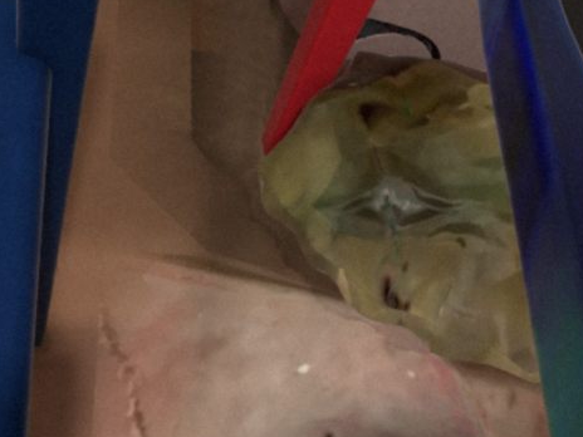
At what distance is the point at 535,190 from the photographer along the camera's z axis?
19.6 centimetres

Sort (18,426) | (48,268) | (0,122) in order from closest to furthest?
(18,426)
(0,122)
(48,268)

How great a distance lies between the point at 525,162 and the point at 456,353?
0.579 meters

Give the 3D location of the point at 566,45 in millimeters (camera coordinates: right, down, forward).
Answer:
(76, -48, 234)

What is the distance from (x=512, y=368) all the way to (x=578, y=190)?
59.4 centimetres

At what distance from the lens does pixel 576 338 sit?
16.4 cm

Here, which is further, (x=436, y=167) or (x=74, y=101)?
(x=436, y=167)

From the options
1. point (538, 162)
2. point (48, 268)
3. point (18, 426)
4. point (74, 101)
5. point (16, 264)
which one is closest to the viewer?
point (538, 162)

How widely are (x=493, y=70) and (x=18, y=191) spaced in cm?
25.4

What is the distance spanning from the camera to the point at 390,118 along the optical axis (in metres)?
0.841

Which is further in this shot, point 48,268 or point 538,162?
point 48,268

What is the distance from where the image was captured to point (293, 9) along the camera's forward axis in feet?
3.427

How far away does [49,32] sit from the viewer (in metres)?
0.440

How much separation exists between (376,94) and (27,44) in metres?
0.467

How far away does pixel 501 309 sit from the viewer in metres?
0.731

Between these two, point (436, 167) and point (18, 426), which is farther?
point (436, 167)

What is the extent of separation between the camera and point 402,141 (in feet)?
2.699

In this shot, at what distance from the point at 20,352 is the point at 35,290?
34 millimetres

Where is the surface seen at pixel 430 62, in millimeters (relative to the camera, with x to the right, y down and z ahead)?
(148, -167, 906)

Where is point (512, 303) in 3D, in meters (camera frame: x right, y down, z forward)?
(0.188, 0.072, 0.730)

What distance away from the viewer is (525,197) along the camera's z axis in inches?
7.88

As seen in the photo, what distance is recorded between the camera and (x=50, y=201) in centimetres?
58.3
